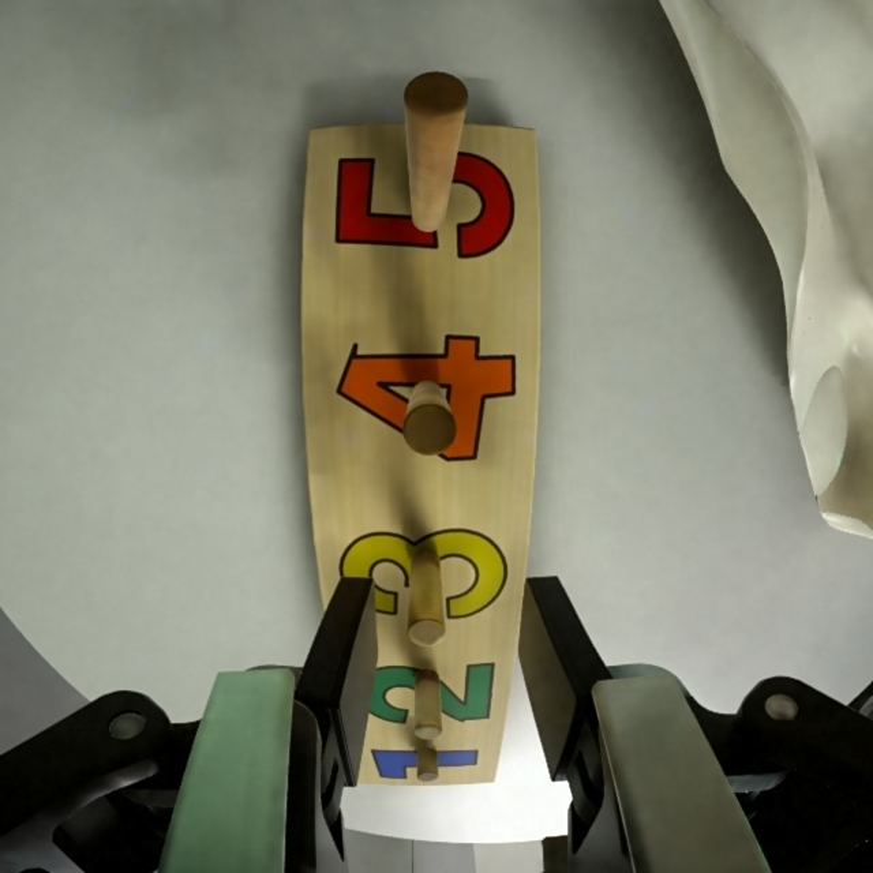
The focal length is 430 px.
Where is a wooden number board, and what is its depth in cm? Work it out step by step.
Location: (433, 321)
Edge pixels: (304, 428), (537, 428)
Size in pixels = 537 - 304 = 233 px
True size ~ 5.4 cm
Distance = focal length * true size / size in pixels = 430 * 5.4 / 233 = 10.0 cm
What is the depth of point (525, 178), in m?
0.085
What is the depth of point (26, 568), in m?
0.118
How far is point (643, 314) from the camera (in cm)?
10.5
